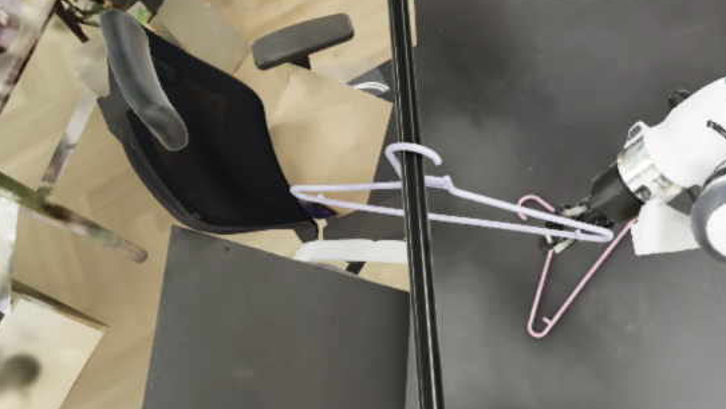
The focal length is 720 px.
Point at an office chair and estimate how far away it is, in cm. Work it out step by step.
Location: (162, 101)
Edges: (119, 9), (257, 231)
Size in the image = sqrt((257 - 119)^2 + (231 - 9)^2) = 261 px
Physical size ≈ 47.9 cm
Distance from the camera = focal length * physical size / size in the image = 720 * 47.9 / 261 = 132.1 cm
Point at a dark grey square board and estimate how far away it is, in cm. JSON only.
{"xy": [271, 396], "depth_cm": 138.9}
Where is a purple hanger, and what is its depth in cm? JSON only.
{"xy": [442, 183], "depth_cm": 74.0}
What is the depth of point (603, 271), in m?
1.359
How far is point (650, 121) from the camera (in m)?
1.438
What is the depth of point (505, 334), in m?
1.357
